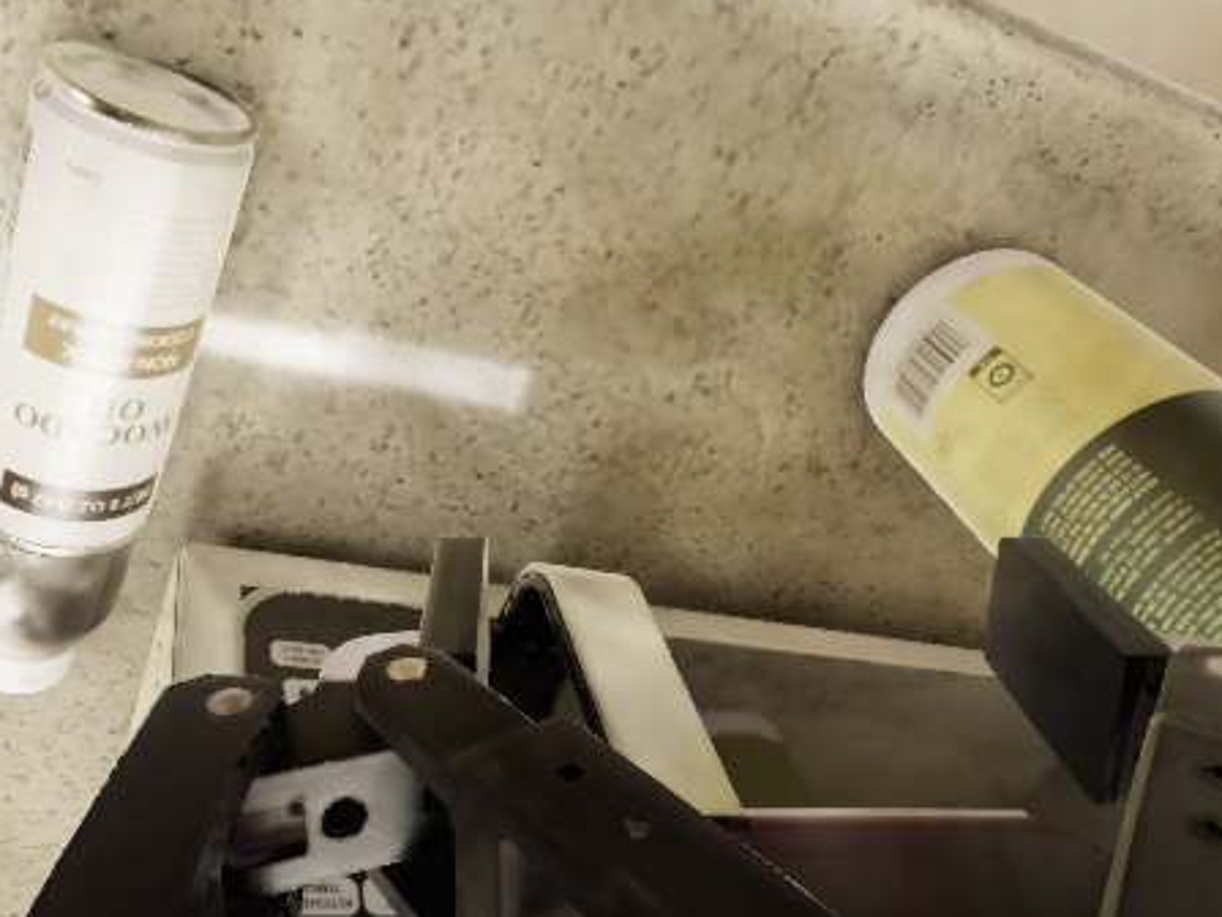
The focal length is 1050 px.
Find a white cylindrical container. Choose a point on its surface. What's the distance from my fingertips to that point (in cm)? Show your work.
Where the fingertips would meet: pixel (727, 566), depth ≈ 17.2 cm
White cylindrical container: pixel (107, 290), depth ≈ 25.5 cm
Forward = object depth - fingertip depth = 25.5 - 17.2 = 8.3 cm
Right of the fingertips ≈ -13.6 cm
Down from the fingertips ≈ -5.8 cm
Total distance = √(forward² + right² + down²) = √(8.3² + (-13.6)² + (-5.8)²) = 17.0 cm
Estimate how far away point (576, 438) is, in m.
0.381
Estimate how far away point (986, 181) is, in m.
0.361
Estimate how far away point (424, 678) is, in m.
0.114
